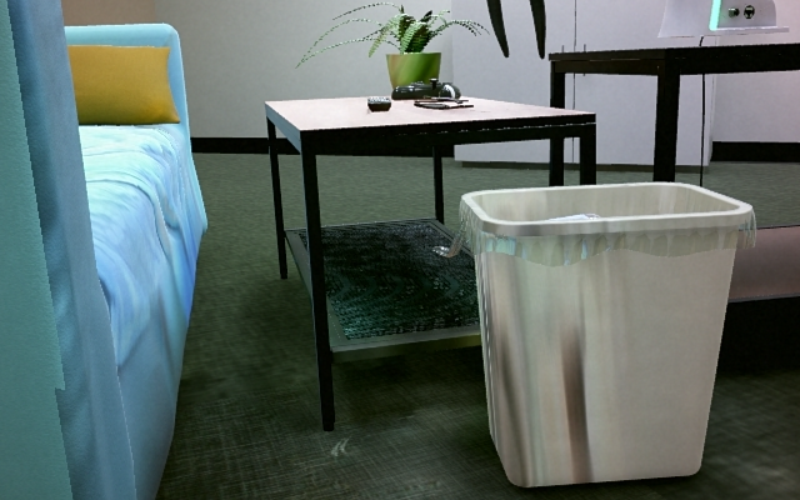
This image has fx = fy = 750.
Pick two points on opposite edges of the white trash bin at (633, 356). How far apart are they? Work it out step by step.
True size ≈ 40.6 cm
Edges: (591, 185), (606, 481)
Size in the image = √((606 - 591)² + (481 - 185)²) = 296 px
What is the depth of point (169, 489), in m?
1.014
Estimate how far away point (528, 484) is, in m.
0.976
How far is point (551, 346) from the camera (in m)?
0.916
